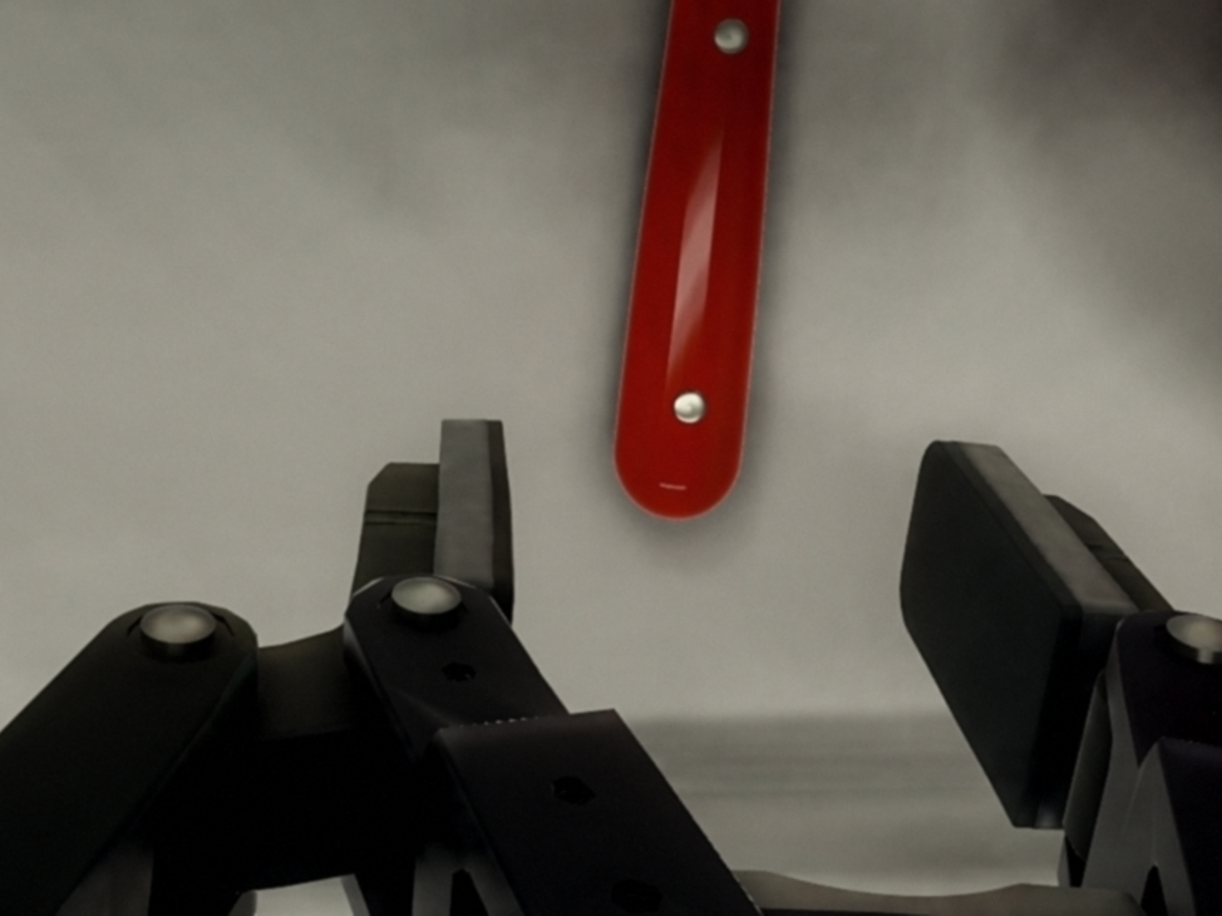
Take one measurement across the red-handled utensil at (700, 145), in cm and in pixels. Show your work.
Actual size ≈ 1.6 cm
Endpoints: (651, 141), (768, 152)
Size in pixels = √((768 − 651)² + (152 − 141)²) = 118 px
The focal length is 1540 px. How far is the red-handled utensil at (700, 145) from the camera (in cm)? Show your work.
Depth = focal length × actual size ÷ size in pixels = 1540 × 1.6 ÷ 118 = 20.9 cm
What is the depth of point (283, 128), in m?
0.220
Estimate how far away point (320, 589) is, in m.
0.228
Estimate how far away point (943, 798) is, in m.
0.223
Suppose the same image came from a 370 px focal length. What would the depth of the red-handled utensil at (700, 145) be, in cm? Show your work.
Depth = focal length × actual size ÷ size in pixels = 370 × 1.6 ÷ 118 = 5.0 cm
